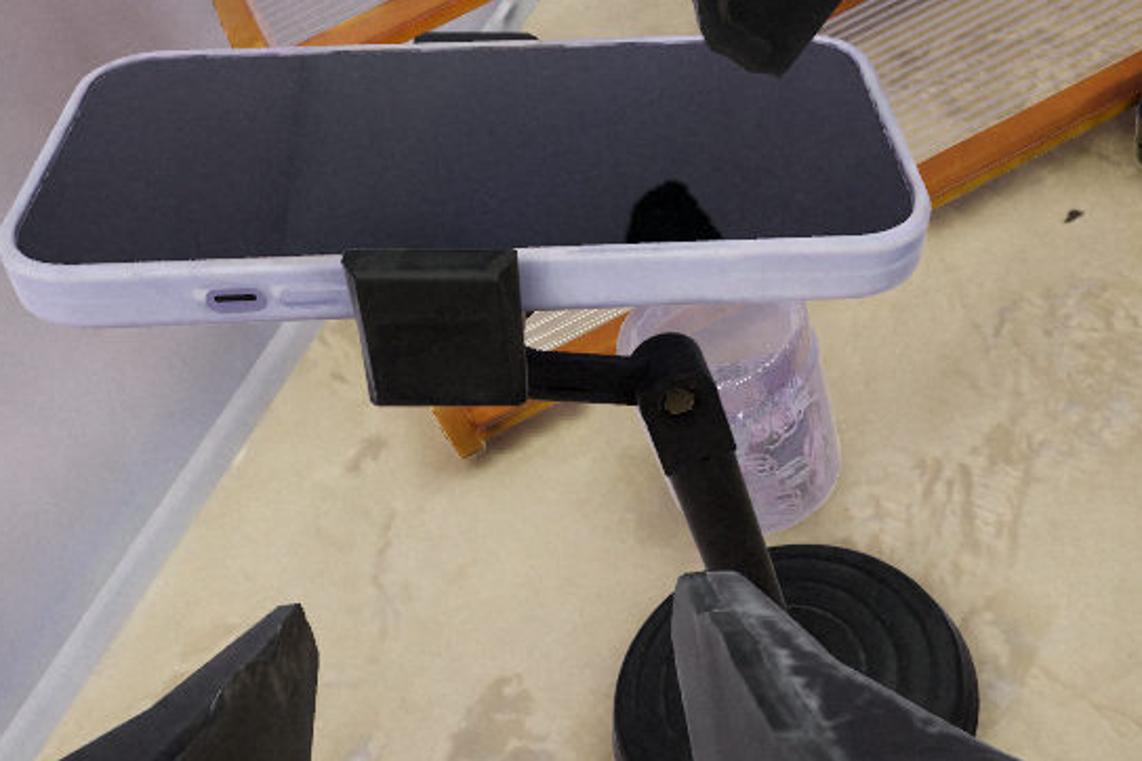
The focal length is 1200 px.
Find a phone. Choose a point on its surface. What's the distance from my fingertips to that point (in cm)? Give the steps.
Where the fingertips would meet: pixel (509, 566), depth ≈ 14.6 cm
Phone: pixel (730, 169), depth ≈ 20.4 cm
Forward = object depth − fingertip depth = 20.4 − 14.6 = 5.8 cm
Right of the fingertips ≈ 3.1 cm
Down from the fingertips ≈ -6.5 cm
Total distance = √(forward² + right² + down²) = √(5.8² + 3.1² + (-6.5)²) = 9.2 cm
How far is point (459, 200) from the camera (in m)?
0.197
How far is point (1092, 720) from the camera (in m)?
0.347
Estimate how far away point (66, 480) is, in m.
0.514
